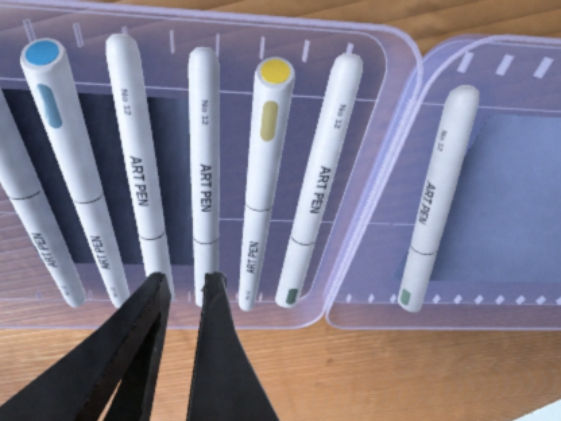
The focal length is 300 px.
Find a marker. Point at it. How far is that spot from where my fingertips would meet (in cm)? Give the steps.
Where the fingertips would meet: pixel (189, 282), depth ≈ 11.2 cm
Marker: pixel (124, 77), depth ≈ 9.2 cm
Ahead = object depth − fingertip depth = 9.2 − 11.2 = -2.0 cm
Right of the fingertips ≈ -1.7 cm
Down from the fingertips ≈ -6.7 cm
Straight-line distance = √(ahead² + right² + down²) = √((-2.0)² + (-1.7)² + (-6.7)²) = 7.2 cm
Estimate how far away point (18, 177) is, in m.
0.113
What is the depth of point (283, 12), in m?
0.094
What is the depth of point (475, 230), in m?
0.155
